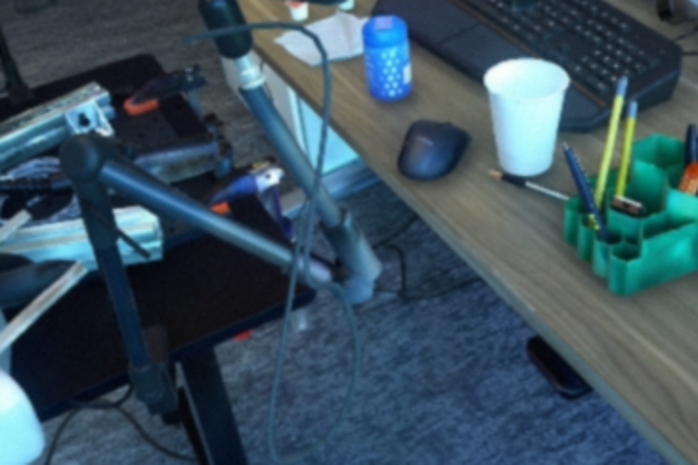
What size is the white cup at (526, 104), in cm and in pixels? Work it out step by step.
Physical size: about 12.8 cm
Opposite edges: (526, 59), (526, 175)
Size in pixels = 175 - 59 = 116 px
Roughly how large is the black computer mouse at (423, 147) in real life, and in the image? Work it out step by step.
Physical size: about 6.5 cm
Opposite edges: (405, 138), (456, 164)
Size in pixels = sqrt((456 - 405)^2 + (164 - 138)^2) = 57 px
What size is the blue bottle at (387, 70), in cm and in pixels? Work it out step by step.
Physical size: about 10.9 cm
Opposite edges: (383, 15), (390, 101)
Size in pixels = sqrt((390 - 383)^2 + (101 - 15)^2) = 86 px
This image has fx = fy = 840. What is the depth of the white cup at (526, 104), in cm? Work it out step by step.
Depth = focal length * physical size / size in pixels = 840 * 12.8 / 116 = 92.7 cm
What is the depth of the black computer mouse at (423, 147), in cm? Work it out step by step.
Depth = focal length * physical size / size in pixels = 840 * 6.5 / 57 = 95.8 cm
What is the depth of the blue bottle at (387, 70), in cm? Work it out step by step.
Depth = focal length * physical size / size in pixels = 840 * 10.9 / 86 = 106.5 cm
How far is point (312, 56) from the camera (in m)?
1.209
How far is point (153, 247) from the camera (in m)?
0.827
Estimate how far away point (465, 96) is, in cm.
108.4
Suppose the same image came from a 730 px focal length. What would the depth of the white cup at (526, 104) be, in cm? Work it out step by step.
Depth = focal length * physical size / size in pixels = 730 * 12.8 / 116 = 80.6 cm
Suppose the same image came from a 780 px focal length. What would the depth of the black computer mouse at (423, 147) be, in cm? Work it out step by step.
Depth = focal length * physical size / size in pixels = 780 * 6.5 / 57 = 88.9 cm
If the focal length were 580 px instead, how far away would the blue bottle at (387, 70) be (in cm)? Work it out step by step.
Depth = focal length * physical size / size in pixels = 580 * 10.9 / 86 = 73.5 cm
